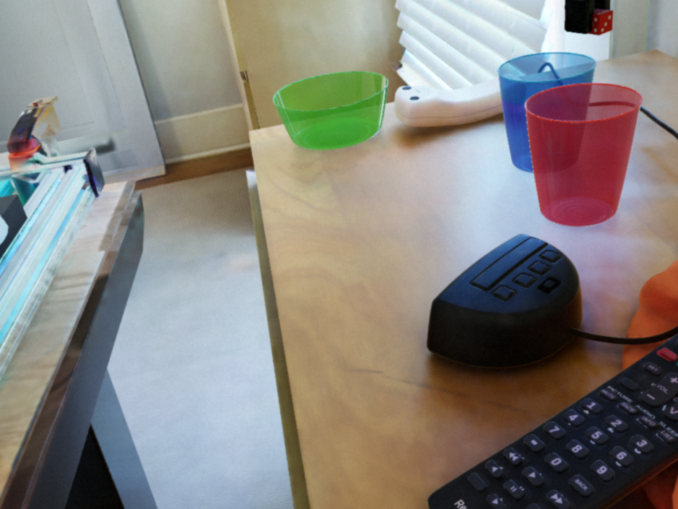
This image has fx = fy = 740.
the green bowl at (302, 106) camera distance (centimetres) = 81.0
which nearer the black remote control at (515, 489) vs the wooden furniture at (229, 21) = black remote control
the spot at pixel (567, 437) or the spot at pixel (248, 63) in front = spot at pixel (567, 437)
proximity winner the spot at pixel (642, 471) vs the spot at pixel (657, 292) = spot at pixel (642, 471)
